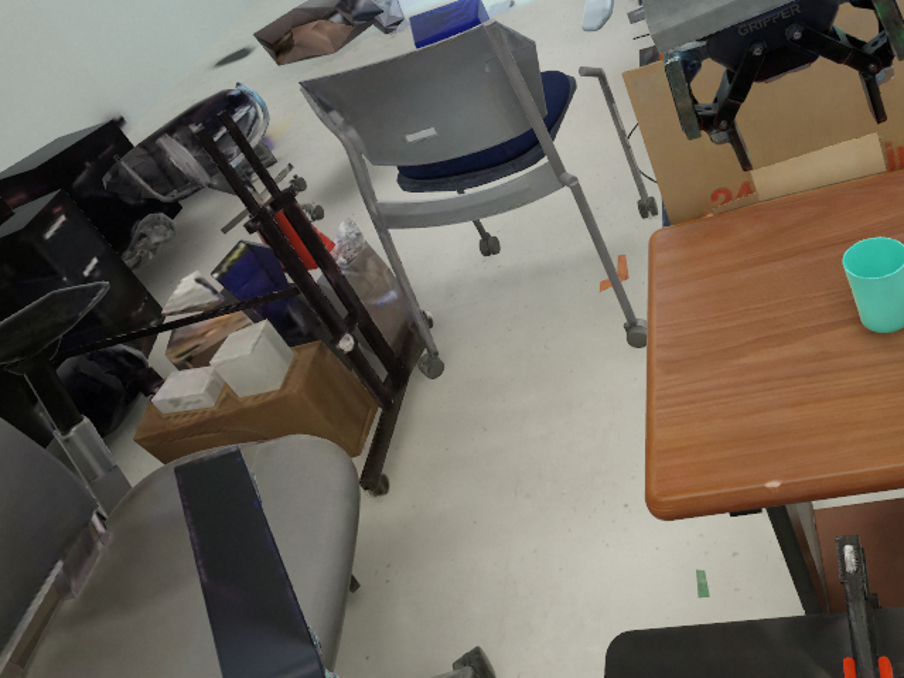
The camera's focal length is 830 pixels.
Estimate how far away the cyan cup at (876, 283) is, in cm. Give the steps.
Actual size ≈ 7.5 cm
Endpoints: (873, 237), (880, 332)
Size in the image = √((880 − 873)² + (332 − 237)²) = 95 px
Distance = focal length × actual size / size in the image = 830 × 7.5 / 95 = 65.5 cm
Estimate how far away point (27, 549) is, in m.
1.107
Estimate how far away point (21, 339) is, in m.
1.568
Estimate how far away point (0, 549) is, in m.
1.081
